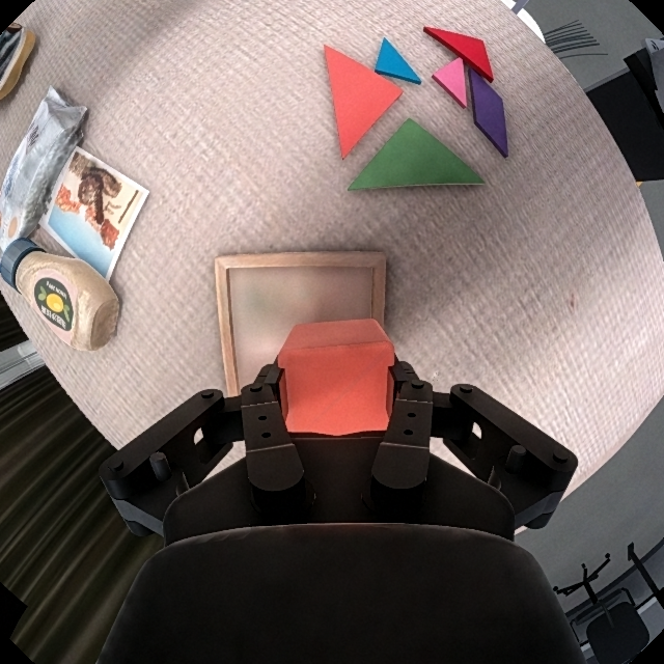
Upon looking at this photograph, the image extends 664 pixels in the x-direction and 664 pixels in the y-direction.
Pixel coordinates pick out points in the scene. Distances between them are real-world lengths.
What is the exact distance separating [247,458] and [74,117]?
1.116 feet

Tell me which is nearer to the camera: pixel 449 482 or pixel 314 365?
pixel 449 482

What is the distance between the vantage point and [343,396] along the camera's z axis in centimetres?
14.0

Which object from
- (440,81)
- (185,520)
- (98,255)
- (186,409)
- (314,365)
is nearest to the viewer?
(185,520)

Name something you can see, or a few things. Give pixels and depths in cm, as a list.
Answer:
- green large triangle (417,161): 18.4 cm
- dark red medium triangle (466,45): 14.7 cm
- mayonnaise bottle (72,313): 18.8 cm
- snack bag (20,205): 16.9 cm
- photo card (90,205): 20.0 cm
- purple parallelogram (489,117): 16.8 cm

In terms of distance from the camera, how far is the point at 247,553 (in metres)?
0.025

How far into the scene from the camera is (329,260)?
0.204 metres

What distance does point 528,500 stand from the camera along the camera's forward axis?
6.0cm

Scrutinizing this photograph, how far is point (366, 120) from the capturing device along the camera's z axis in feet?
0.580

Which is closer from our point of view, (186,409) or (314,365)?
(186,409)

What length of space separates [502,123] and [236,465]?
0.264m

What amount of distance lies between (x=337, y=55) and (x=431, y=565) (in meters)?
0.264

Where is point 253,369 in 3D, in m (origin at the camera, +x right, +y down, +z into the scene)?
(-0.062, 0.030, 0.236)

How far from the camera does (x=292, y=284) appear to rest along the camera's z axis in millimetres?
216

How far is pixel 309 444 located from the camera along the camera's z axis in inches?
3.26

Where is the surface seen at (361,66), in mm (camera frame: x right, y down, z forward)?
(21, -192, 163)

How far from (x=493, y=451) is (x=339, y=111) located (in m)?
0.217

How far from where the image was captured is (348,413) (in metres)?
0.143
